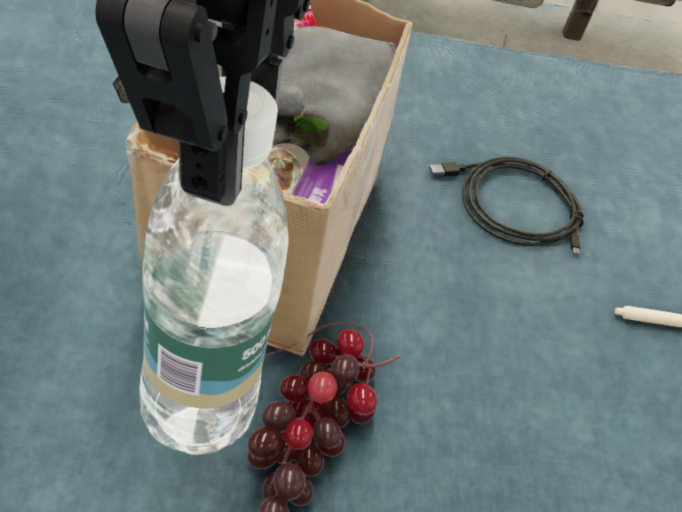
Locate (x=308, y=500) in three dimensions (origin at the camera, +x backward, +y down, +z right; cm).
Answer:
(-45.9, 15.3, -2.0)

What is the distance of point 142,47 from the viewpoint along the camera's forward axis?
183mm

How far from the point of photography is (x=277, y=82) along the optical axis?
0.923ft

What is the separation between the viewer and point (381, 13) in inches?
22.97

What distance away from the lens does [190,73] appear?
0.614ft

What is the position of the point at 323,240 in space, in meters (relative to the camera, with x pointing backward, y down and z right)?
(-0.452, -0.010, -0.011)

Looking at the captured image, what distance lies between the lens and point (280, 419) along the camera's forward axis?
0.455 metres

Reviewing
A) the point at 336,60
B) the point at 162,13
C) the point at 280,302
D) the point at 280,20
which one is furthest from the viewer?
the point at 336,60

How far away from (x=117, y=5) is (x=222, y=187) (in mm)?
96

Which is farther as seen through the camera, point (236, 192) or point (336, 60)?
point (336, 60)

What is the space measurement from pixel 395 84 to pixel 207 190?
13.93 inches

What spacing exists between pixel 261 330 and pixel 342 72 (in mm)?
258

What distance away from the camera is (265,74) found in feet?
0.912

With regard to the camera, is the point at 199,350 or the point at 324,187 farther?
the point at 324,187

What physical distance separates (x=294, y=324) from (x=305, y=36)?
21.6 centimetres

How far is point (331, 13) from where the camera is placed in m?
0.599

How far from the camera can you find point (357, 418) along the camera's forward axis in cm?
50.2

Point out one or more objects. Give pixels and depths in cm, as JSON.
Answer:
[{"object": "cream stick", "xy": [658, 318], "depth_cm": 60.6}, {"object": "black cable", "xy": [568, 198], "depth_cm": 70.0}, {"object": "water bottle", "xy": [208, 364], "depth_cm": 34.1}, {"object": "grapes", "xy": [329, 411], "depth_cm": 49.8}]
